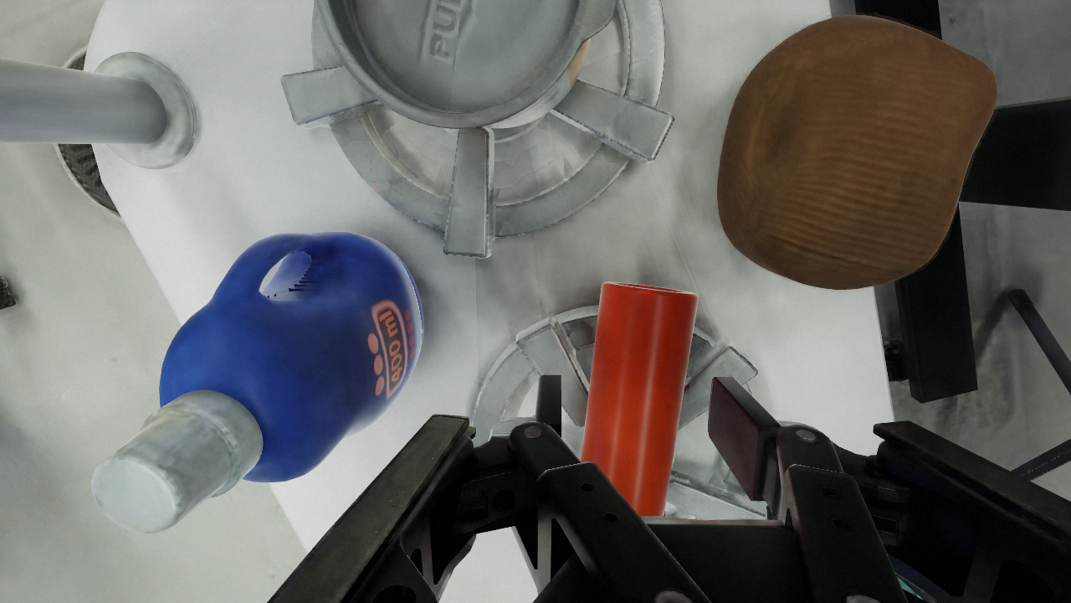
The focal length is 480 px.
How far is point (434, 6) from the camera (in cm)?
12.1
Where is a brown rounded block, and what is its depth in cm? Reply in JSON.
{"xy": [813, 168], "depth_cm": 12.6}
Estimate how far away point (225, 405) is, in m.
0.113
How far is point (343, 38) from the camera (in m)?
0.114
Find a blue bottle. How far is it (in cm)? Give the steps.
Location: (366, 315)
Edges: (221, 281), (378, 418)
Apparent size = √((378 − 221)² + (418 − 281)²) = 208 px
Physical size ≈ 6.5 cm
Depth = focal length × physical size / apparent size = 480 × 6.5 / 208 = 15.0 cm
